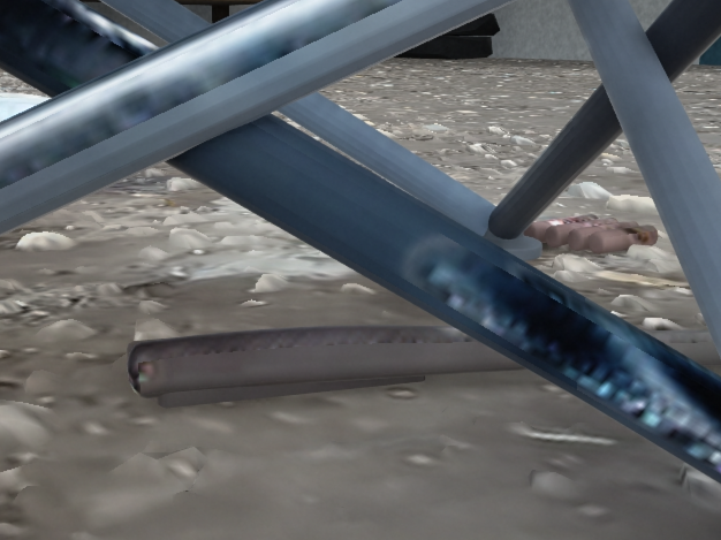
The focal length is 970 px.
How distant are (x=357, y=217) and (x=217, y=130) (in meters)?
0.025

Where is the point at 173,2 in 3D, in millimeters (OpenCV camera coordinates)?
(-74, -105, 380)

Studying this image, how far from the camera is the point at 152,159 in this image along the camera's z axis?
0.145 meters

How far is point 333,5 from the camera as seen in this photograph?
0.140 m

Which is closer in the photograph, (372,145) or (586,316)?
(586,316)

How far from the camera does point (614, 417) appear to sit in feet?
0.535

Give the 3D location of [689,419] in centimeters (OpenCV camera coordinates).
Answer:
(5.4, 2.5, 15.9)

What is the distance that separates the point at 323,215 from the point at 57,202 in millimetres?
40

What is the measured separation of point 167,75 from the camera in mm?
140

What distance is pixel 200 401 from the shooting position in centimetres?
23.8

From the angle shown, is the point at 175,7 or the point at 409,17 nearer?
the point at 409,17

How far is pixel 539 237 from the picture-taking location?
0.429m

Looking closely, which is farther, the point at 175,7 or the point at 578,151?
the point at 175,7

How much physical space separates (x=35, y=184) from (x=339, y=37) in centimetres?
5.0

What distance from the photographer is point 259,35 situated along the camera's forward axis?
140mm

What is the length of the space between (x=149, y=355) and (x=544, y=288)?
0.366 feet

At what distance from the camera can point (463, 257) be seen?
154mm
